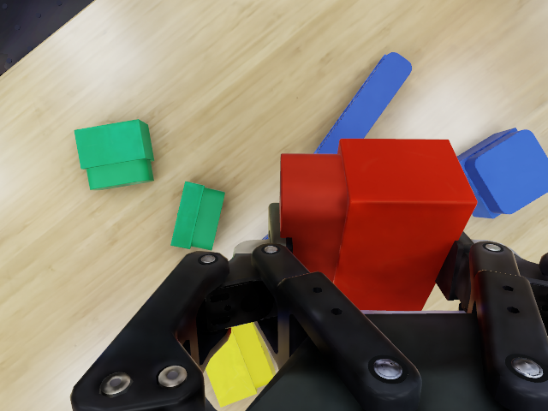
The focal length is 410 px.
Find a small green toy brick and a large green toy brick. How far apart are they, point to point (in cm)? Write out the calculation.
Small green toy brick: pixel (195, 224), depth ≈ 39.7 cm
Large green toy brick: pixel (108, 164), depth ≈ 39.7 cm
Offset in the image plane ≈ 10.1 cm
Depth offset = 39.7 − 39.7 = 0.0 cm
Distance = √(offset in the image plane² + depth offset²) = √(10.1² + 0.0²) = 10.1 cm
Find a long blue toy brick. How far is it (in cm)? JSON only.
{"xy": [379, 97], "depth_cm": 38.6}
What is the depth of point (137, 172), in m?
0.397
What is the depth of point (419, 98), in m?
0.426
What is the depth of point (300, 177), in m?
0.132
